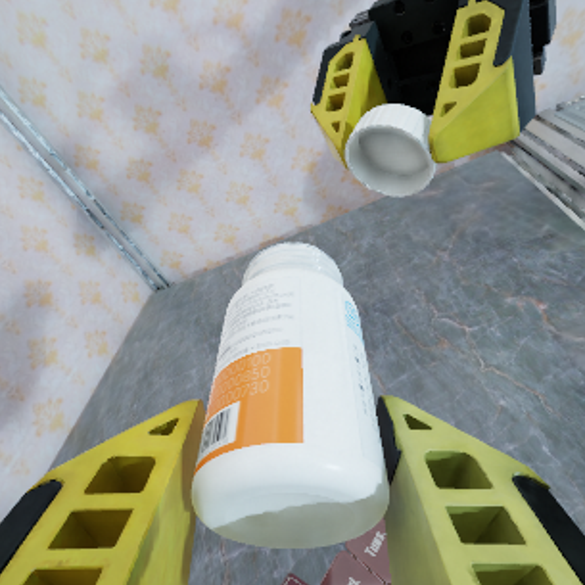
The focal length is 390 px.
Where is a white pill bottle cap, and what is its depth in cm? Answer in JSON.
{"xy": [397, 135], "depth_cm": 17.6}
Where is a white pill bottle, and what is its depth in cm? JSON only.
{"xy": [280, 476], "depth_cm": 7.1}
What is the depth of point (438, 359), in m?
0.358
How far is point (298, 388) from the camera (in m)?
0.083
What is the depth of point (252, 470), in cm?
7.2
